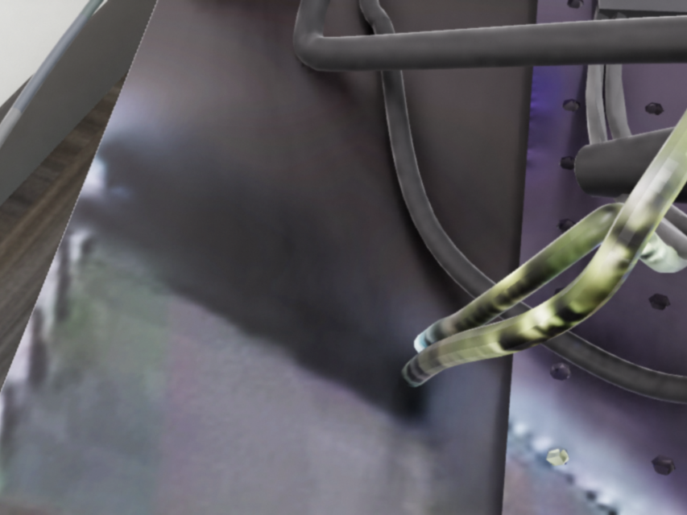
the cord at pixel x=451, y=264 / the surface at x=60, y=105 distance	1278 millimeters
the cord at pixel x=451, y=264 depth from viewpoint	343 millimeters
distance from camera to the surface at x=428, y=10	439 millimeters
